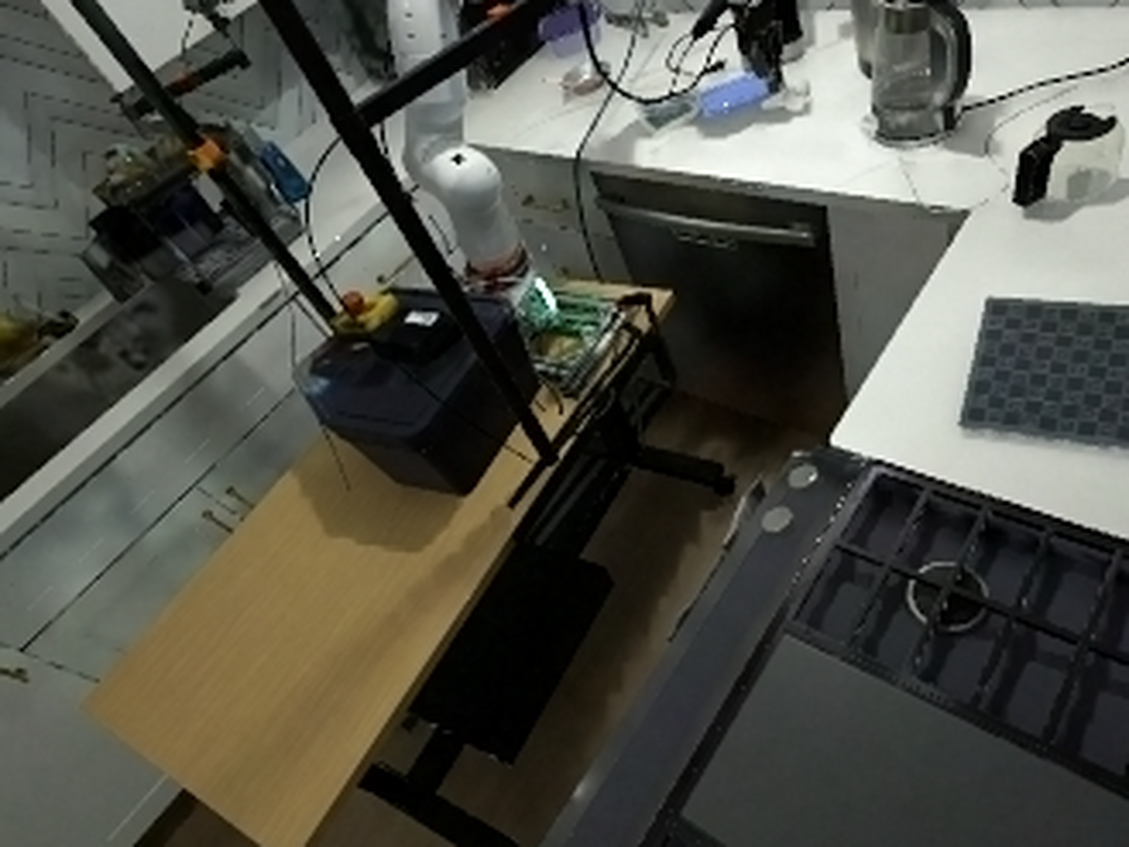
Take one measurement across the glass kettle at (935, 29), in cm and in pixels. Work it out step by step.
Physical size ≈ 15.6 cm
Edges: (875, 29), (971, 29)
Apparent size = 971 − 875 = 96 px
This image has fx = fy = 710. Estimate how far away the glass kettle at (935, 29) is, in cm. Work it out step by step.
Depth = focal length × physical size ÷ apparent size = 710 × 15.6 ÷ 96 = 115.4 cm
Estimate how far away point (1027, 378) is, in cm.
88.6
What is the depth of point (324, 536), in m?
1.348
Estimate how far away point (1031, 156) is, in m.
1.022
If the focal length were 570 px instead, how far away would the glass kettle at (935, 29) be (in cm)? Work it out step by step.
Depth = focal length × physical size ÷ apparent size = 570 × 15.6 ÷ 96 = 92.6 cm
